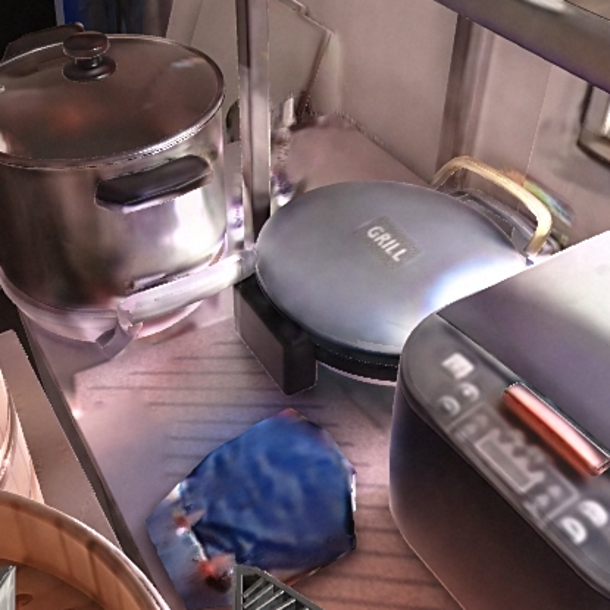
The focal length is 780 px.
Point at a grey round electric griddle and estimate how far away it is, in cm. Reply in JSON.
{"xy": [397, 244], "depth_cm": 79.9}
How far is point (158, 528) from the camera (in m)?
0.672
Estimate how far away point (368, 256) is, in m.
0.786
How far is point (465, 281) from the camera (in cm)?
76.3
